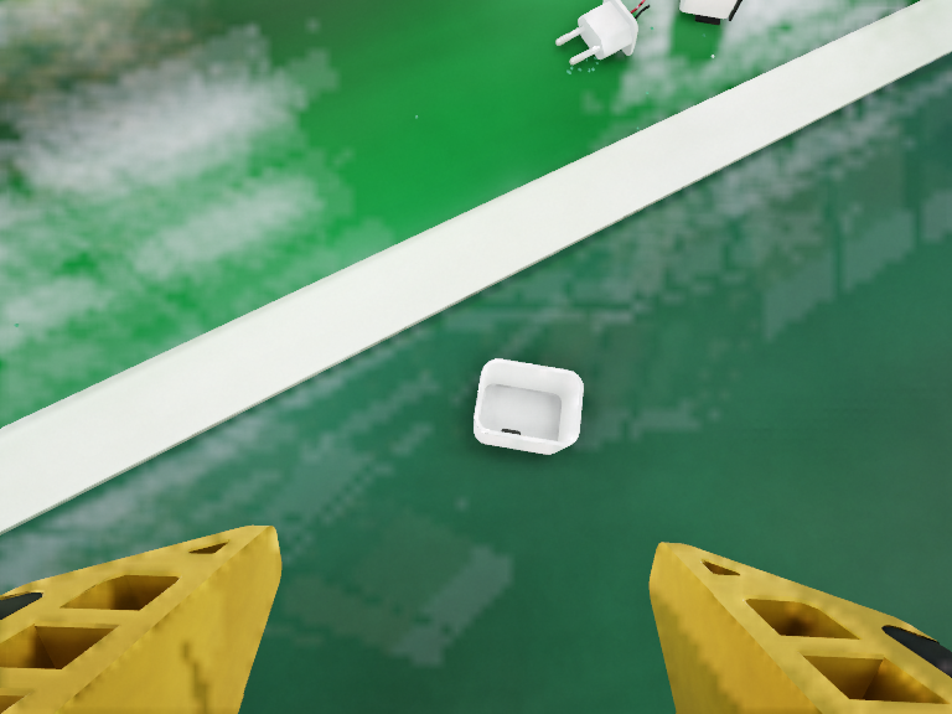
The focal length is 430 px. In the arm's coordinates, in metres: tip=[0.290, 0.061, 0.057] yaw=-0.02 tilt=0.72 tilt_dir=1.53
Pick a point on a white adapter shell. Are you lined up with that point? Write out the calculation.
White adapter shell: at (518, 410)
Where the gripper would land if it went straight down: (463, 525)
Error right in the image ≈ 0.021 m
Error up in the image ≈ 0.048 m
Image right, in the arm's axes = (cos(yaw), sin(yaw)) = (cos(-0.02), sin(-0.02)) = (1.000, -0.020)
Image up, in the arm's axes = (-sin(yaw), cos(yaw)) = (0.020, 1.000)
Move = error right × image right + error up × image up = 0.021 × (1.000, -0.020) + 0.048 × (0.020, 1.000) = (0.022, 0.048) m
Target = tip + move = (0.290, 0.061) + (0.022, 0.048) = (0.312, 0.109) m
Length of the move = √(0.022² + 0.048²) = 0.053 m
Lined up (within 0.02 m)? 0.053 ≥ 0.02, so no
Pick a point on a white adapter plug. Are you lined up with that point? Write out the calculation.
White adapter plug: at (601, 27)
Where the gripper would land if it went straight down: (463, 525)
Error right in the image ≈ 0.066 m
Error up in the image ≈ 0.280 m
Image right, in the arm's axes = (cos(yaw), sin(yaw)) = (cos(-0.02), sin(-0.02)) = (1.000, -0.020)
Image up, in the arm's axes = (-sin(yaw), cos(yaw)) = (0.020, 1.000)
Move = error right × image right + error up × image up = 0.066 × (1.000, -0.020) + 0.280 × (0.020, 1.000) = (0.072, 0.279) m
Target = tip + move = (0.290, 0.061) + (0.072, 0.279) = (0.362, 0.340) m
Length of the move = √(0.072² + 0.279²) = 0.288 m
Lined up (within 0.02 m)? 0.288 ≥ 0.02, so no
